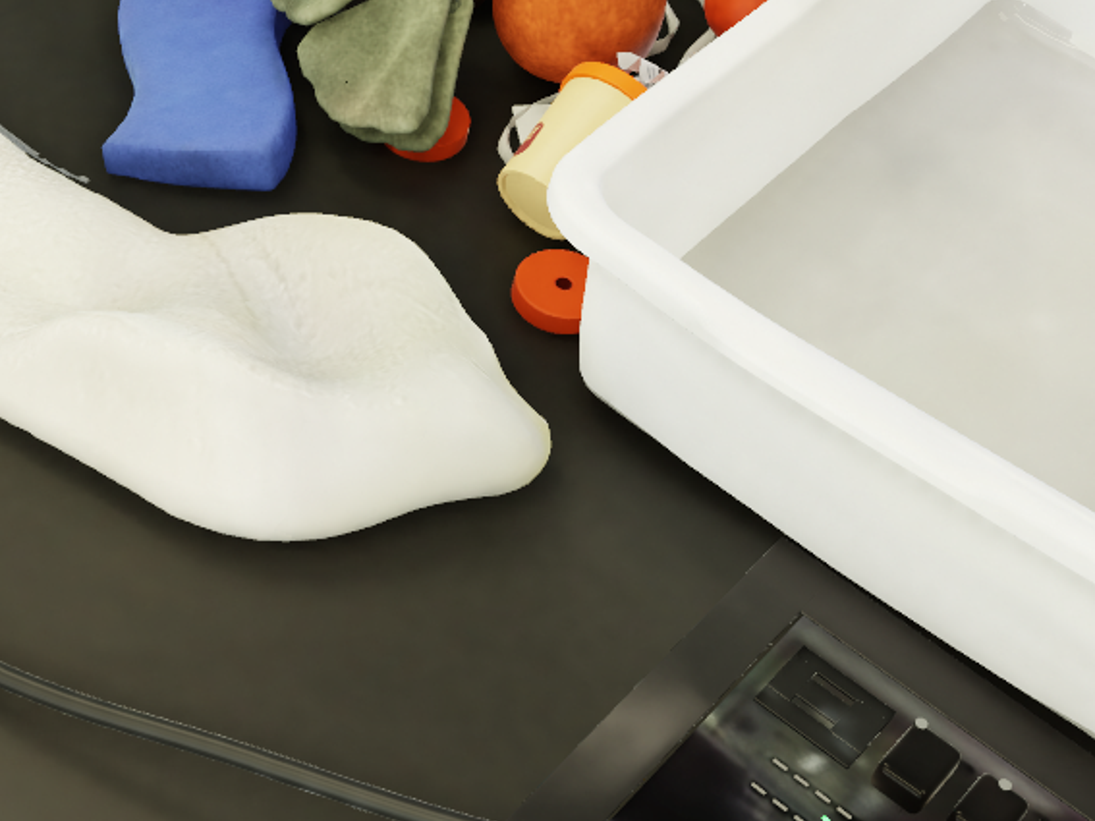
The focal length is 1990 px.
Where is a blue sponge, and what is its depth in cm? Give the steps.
Location: (186, 111)
Endpoints: (127, 70), (289, 81)
Apparent size = sqrt((289 - 127)^2 + (81 - 70)^2) = 162 px
Real size ≈ 6.6 cm
Distance from the camera = focal length * real size / apparent size = 1990 * 6.6 / 162 = 81.1 cm
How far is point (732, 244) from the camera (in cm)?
76.4
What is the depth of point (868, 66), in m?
0.799
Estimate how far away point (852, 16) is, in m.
0.754
